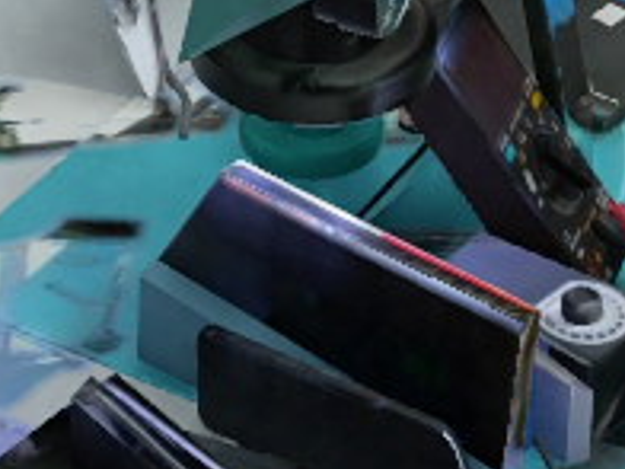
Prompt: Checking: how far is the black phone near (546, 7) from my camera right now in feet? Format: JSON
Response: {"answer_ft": 9.8}

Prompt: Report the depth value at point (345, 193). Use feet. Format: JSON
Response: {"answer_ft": 10.0}

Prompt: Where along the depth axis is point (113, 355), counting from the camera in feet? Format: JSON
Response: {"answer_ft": 9.7}

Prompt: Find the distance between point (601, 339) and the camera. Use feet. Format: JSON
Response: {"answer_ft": 9.5}

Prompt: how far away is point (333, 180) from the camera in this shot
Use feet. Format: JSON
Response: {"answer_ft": 10.0}

